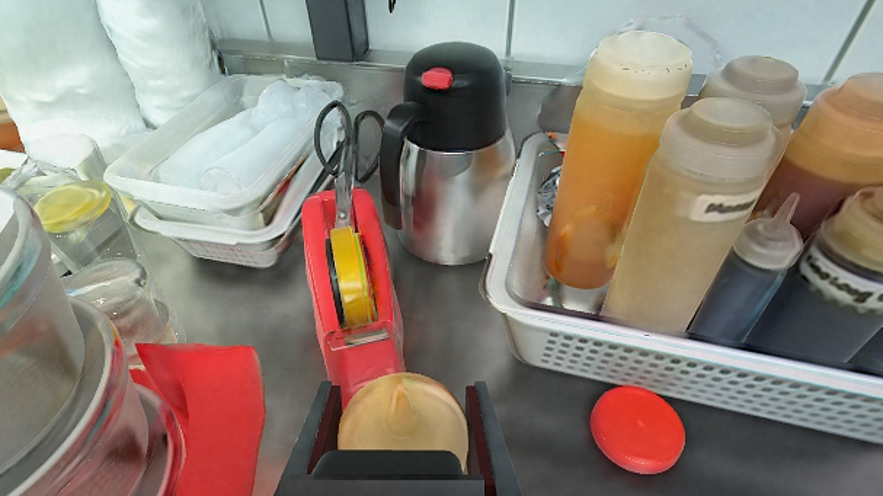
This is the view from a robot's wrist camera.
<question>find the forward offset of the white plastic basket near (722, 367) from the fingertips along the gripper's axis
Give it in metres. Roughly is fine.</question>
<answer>0.15</answer>
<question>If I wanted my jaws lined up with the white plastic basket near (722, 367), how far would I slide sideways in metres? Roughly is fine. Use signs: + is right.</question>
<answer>0.21</answer>
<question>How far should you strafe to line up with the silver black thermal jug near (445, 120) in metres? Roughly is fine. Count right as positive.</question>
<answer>0.03</answer>
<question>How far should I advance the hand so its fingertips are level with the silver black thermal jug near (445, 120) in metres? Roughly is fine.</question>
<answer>0.29</answer>
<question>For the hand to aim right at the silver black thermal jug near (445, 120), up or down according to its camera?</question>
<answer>up</answer>
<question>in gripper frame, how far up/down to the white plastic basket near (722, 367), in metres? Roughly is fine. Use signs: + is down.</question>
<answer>0.08</answer>
